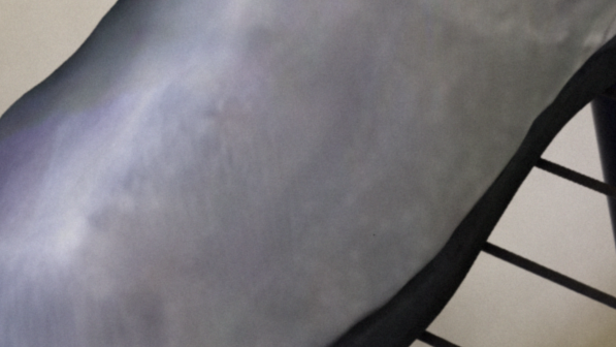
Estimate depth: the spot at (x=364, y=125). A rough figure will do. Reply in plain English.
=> 20in or so.
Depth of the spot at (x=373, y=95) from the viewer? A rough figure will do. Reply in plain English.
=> I'd say 20in.
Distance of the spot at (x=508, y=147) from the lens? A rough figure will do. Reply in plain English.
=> I'd say 22in.
